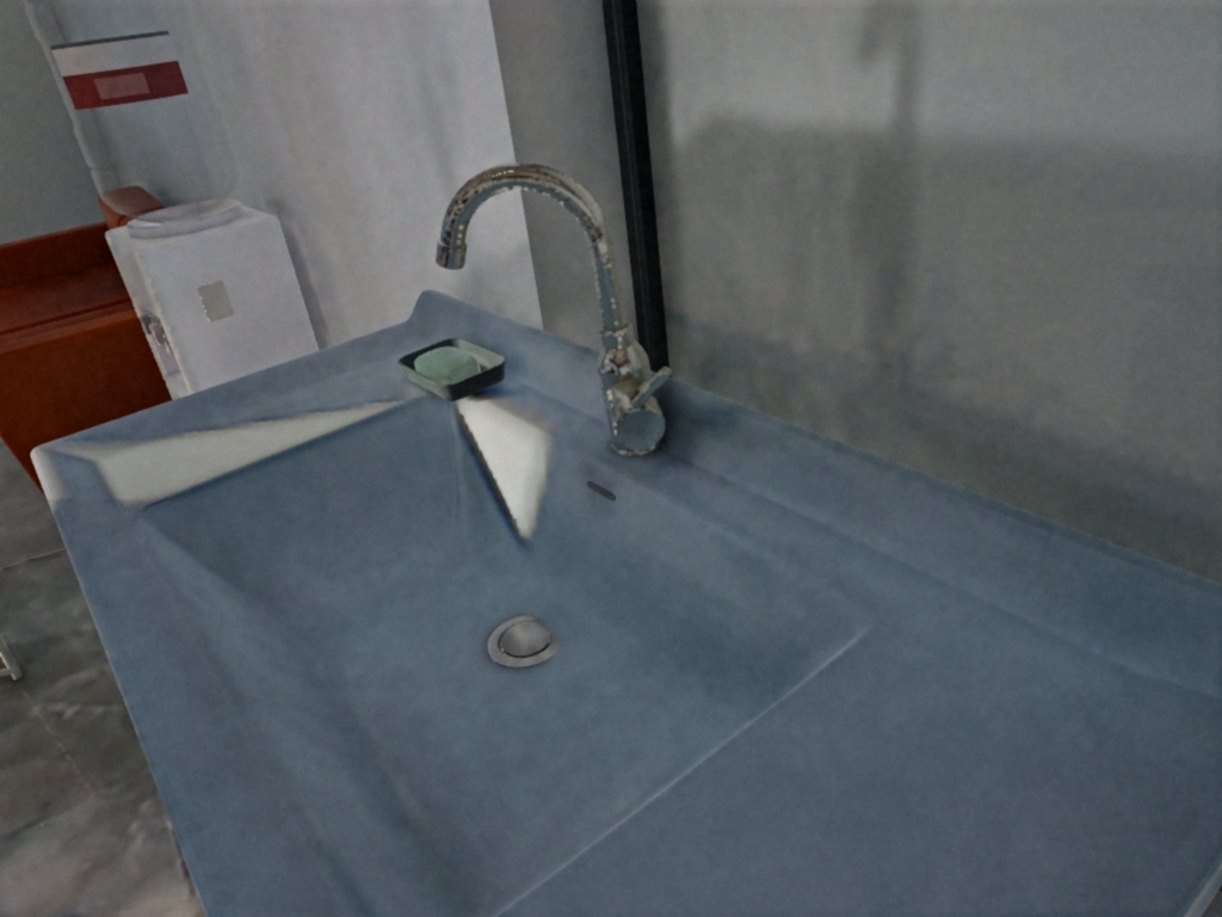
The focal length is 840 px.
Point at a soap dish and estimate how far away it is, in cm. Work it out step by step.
Location: (489, 376)
Endpoints: (417, 383), (495, 352)
Size in the image = sqrt((495 - 417)^2 + (383 - 352)^2) = 84 px
True size: about 9.5 cm
Depth = focal length * true size / size in the image = 840 * 9.5 / 84 = 95.0 cm
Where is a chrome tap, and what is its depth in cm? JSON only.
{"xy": [616, 351], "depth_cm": 72.7}
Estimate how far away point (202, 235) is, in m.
1.628
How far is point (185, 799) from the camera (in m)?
0.470
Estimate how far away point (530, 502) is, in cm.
85.6
